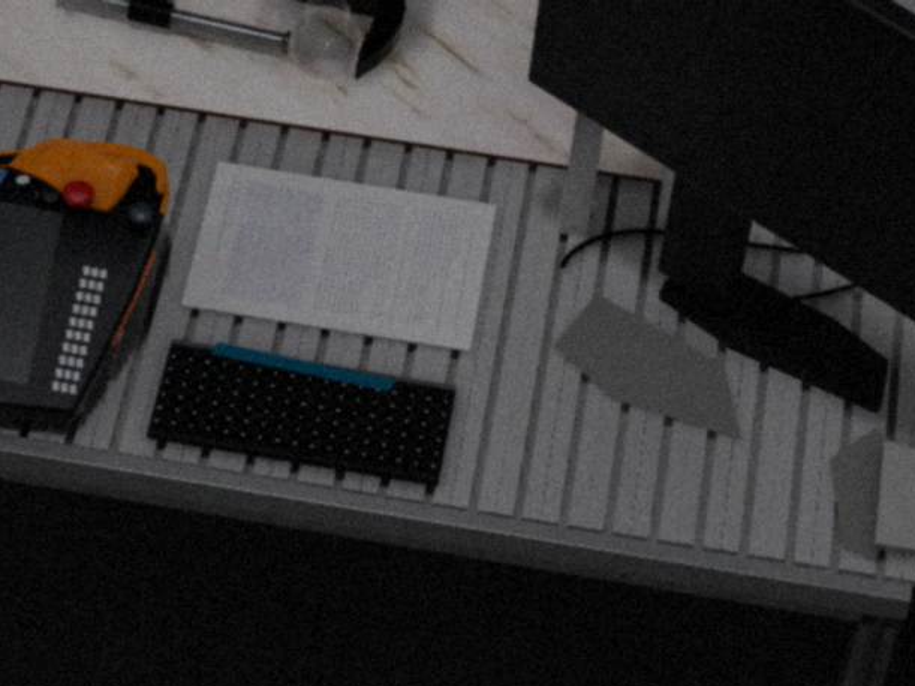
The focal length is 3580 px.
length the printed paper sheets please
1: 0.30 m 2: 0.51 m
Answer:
1: 0.30 m
